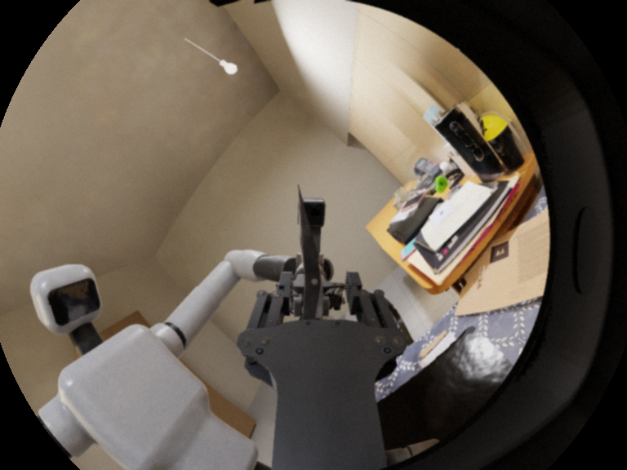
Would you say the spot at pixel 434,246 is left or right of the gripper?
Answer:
Right for the spot at pixel 434,246.
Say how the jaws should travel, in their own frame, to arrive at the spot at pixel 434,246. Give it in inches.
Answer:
Using the gripper's own axes, the move from the fingertips to the spot at pixel 434,246 is 11.3 inches to the right, 5.5 inches down and 11.2 inches forward.
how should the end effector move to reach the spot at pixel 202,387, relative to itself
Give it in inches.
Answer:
Estimate: 8.8 inches to the left, 12.3 inches down and 1.2 inches forward.
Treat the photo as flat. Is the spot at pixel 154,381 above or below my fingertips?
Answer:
In the photo, the spot at pixel 154,381 is below the fingertips.
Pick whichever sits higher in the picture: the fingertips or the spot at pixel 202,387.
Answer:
The fingertips are higher in the picture.
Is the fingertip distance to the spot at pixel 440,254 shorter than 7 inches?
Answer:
Nope
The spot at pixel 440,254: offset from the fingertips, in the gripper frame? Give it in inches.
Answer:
In the end effector's frame, the offset from the fingertips to the spot at pixel 440,254 is 11.8 inches to the right, 5.9 inches down and 10.6 inches forward.
